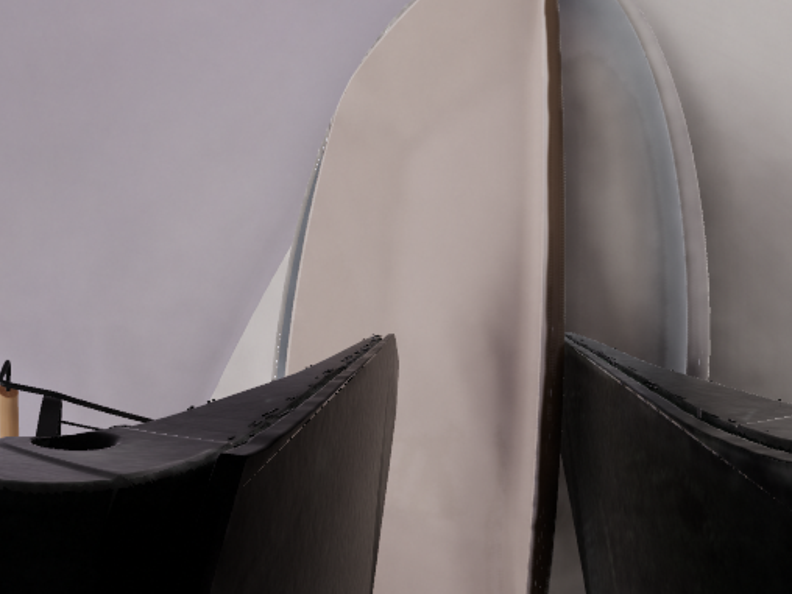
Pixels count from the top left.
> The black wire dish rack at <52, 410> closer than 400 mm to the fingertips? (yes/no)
yes
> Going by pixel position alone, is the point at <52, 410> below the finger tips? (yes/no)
yes
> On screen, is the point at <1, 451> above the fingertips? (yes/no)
no
